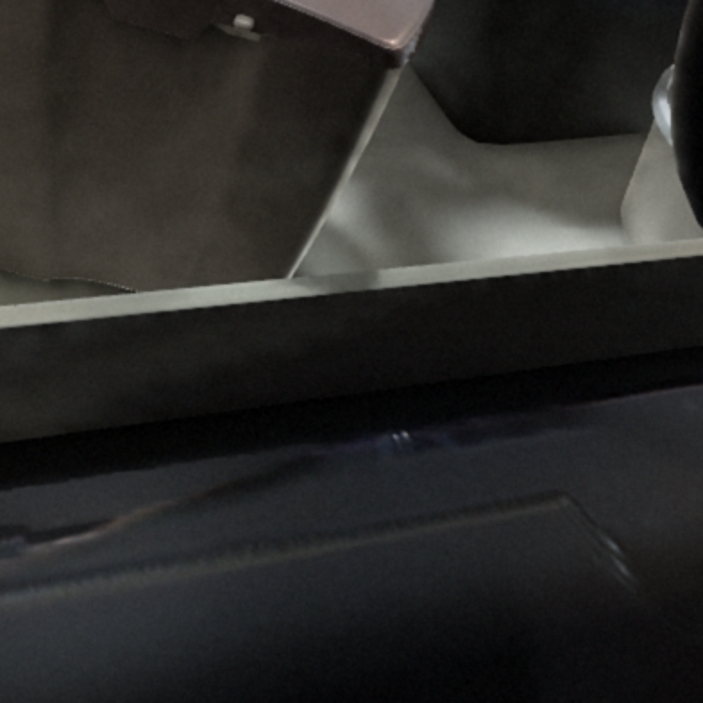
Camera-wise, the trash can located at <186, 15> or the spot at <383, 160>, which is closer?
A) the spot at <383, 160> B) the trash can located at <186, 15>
B) the trash can located at <186, 15>
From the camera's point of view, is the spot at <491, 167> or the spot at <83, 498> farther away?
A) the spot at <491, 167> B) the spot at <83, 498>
A) the spot at <491, 167>
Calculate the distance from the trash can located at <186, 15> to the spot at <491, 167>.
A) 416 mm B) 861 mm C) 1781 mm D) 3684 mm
A) 416 mm
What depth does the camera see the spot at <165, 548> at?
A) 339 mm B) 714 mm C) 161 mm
B) 714 mm
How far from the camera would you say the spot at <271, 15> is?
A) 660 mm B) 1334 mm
A) 660 mm
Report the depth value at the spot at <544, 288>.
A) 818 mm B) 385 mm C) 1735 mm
A) 818 mm
